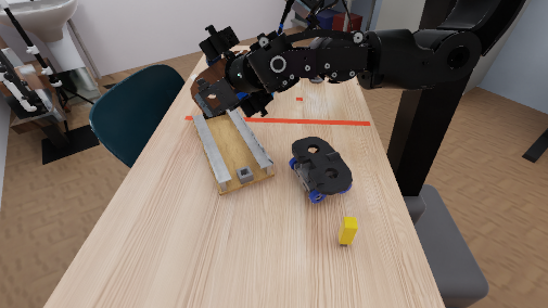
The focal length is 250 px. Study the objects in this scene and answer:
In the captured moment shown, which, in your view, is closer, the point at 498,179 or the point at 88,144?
the point at 498,179

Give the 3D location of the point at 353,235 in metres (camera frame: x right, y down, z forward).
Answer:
(0.122, 0.124, 0.396)

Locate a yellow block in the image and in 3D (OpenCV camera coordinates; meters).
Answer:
(346, 240), at (0.115, 0.135, 0.407)

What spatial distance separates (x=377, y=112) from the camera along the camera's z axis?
6.426ft

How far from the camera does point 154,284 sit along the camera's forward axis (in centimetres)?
39.9

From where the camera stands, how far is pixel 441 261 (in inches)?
36.10

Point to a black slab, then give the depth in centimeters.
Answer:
(323, 179), 45.4 centimeters

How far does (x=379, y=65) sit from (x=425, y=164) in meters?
0.521

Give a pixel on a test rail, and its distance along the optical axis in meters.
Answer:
(232, 137), 0.622 meters

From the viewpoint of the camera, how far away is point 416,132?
62.0 centimetres

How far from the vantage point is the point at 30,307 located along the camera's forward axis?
1.057 meters

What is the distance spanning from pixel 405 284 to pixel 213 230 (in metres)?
0.323

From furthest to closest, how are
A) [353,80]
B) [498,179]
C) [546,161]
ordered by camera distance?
1. [546,161]
2. [498,179]
3. [353,80]

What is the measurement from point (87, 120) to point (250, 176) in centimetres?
198.4

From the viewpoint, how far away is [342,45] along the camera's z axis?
288 millimetres

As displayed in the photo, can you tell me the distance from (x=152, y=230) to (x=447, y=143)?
188.4 centimetres

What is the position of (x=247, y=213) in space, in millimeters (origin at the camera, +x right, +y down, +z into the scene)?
(-50, 109, 483)

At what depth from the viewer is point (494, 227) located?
1.271 meters

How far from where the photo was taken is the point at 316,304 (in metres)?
0.377

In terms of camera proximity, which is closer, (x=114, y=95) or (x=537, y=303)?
(x=114, y=95)
